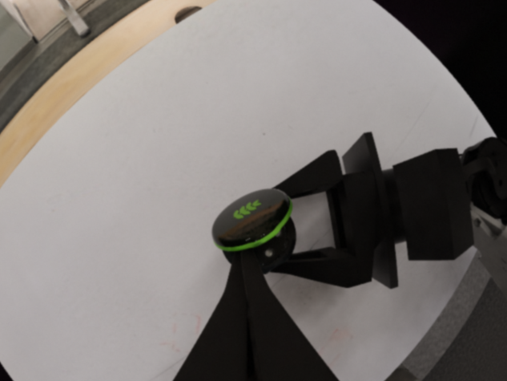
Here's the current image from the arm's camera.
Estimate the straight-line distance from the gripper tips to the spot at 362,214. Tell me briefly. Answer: Approximately 8.1 cm.
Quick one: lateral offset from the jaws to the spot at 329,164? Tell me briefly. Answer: Should be 5.5 cm to the right.
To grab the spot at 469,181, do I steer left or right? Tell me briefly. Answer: From what I can see, right.
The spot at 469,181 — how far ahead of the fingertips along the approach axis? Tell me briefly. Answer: That'd be 2.2 cm.
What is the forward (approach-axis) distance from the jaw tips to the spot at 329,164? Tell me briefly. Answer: Approximately 4.9 cm.
